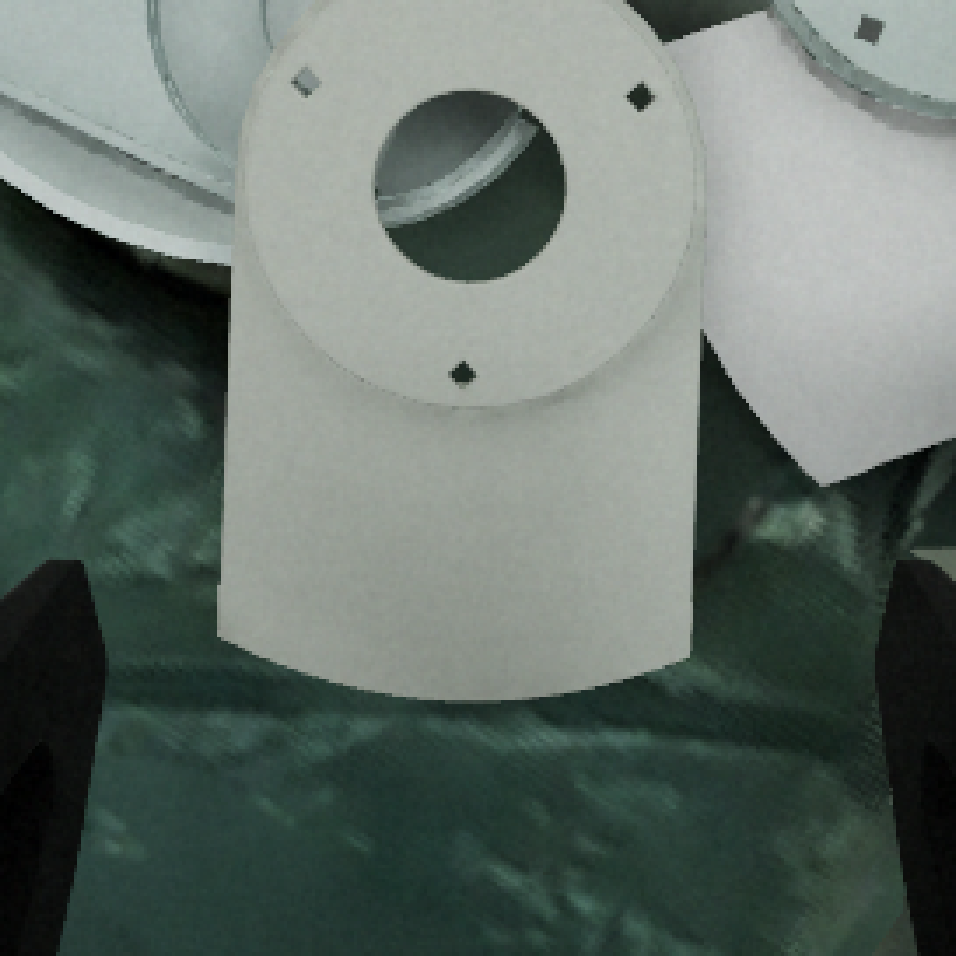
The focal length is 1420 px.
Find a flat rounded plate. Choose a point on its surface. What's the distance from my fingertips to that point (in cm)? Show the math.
Where the fingertips would meet: pixel (489, 608), depth ≈ 12.4 cm
Flat rounded plate: pixel (327, 576), depth ≈ 17.1 cm
Forward = object depth - fingertip depth = 17.1 - 12.4 = 4.7 cm
Right of the fingertips ≈ -2.1 cm
Down from the fingertips ≈ 0.6 cm
Total distance = √(forward² + right² + down²) = √(4.7² + (-2.1)² + 0.6²) = 5.2 cm
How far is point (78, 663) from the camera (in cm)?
11.9
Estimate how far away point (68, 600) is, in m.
0.116
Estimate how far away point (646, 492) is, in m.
0.169
